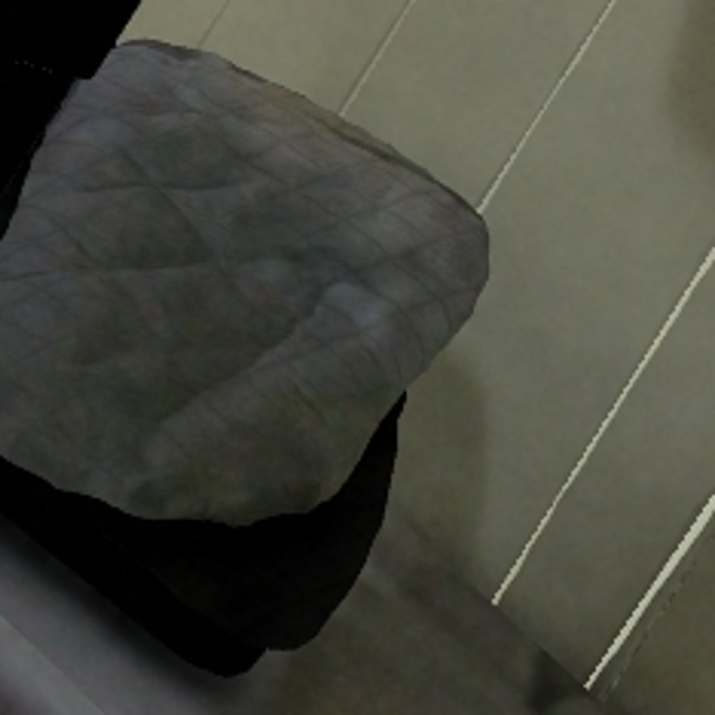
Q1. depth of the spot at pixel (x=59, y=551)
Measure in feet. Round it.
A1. 7 feet

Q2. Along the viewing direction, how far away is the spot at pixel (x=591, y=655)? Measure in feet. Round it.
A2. 7 feet

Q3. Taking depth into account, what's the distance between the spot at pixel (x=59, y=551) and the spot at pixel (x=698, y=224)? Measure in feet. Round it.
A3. 1 foot

